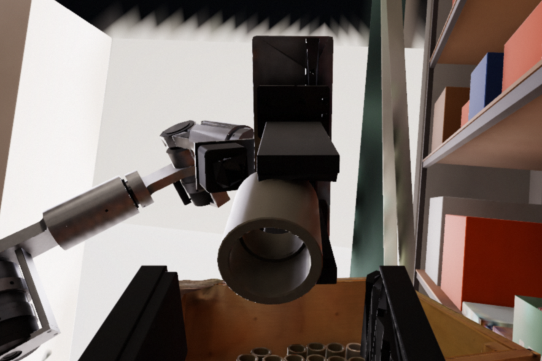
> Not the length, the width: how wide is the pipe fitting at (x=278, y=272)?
Just about 3.0 cm.
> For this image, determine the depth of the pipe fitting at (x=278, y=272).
Close to 14.4 cm.
